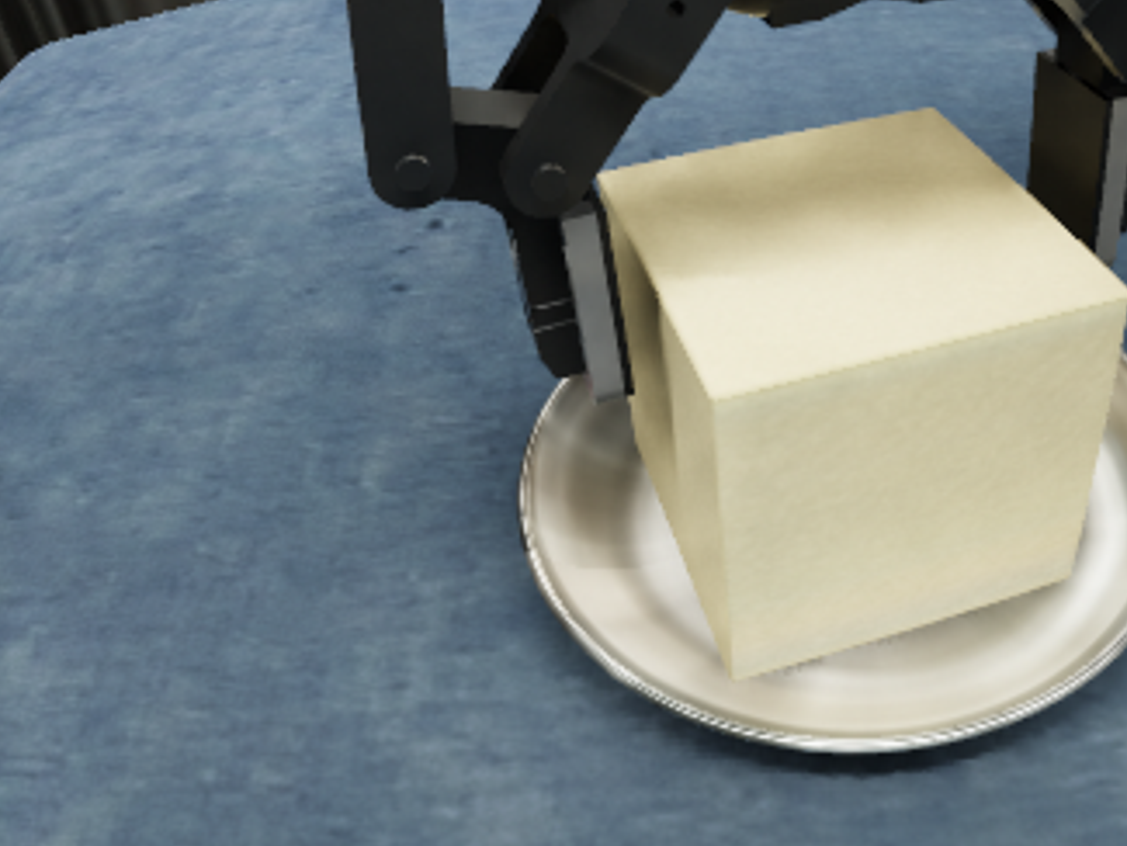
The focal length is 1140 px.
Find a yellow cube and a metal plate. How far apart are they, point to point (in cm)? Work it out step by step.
Yellow cube: pixel (896, 403), depth ≈ 16.5 cm
Metal plate: pixel (625, 584), depth ≈ 22.2 cm
Difference in the image plane ≈ 5.3 cm
Depth difference = 22.2 − 16.5 = 5.7 cm
Straight-line distance = √(difference in the image plane² + depth difference²) = √(5.3² + 5.7²) = 7.8 cm
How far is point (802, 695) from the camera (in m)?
0.198
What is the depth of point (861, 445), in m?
0.169
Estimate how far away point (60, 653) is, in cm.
23.0
